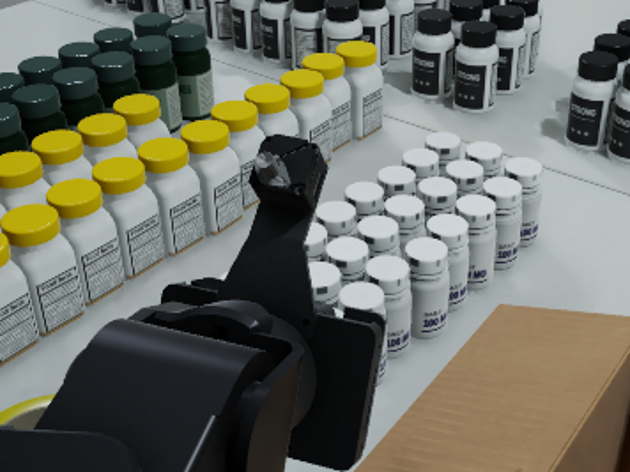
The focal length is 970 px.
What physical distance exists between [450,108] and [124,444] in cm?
88.9

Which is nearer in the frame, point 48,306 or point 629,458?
point 629,458

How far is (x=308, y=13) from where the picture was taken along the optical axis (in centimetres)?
119.7

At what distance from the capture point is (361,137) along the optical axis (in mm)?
1078

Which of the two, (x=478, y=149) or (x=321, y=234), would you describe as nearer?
(x=321, y=234)

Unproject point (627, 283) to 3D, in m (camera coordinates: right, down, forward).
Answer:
(0.275, 0.042, 0.846)

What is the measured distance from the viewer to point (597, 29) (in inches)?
53.06

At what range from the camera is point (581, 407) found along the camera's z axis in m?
0.502

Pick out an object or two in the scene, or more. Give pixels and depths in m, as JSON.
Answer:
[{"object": "yellow capped bottle", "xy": [223, 211], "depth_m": 0.919}, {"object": "black capped bottle", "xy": [434, 73], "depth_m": 1.145}]

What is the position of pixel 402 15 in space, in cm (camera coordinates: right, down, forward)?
(11.2, -28.3, 123.7)

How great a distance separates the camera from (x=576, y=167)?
1022 mm

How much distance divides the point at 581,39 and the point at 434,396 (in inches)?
35.43

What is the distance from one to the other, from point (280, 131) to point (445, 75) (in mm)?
281

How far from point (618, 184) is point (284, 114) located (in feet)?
1.151

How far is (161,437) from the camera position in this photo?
12.38 inches

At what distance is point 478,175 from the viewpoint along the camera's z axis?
0.856m

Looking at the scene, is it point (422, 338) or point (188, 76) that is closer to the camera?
point (422, 338)

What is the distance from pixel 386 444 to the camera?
0.519 metres
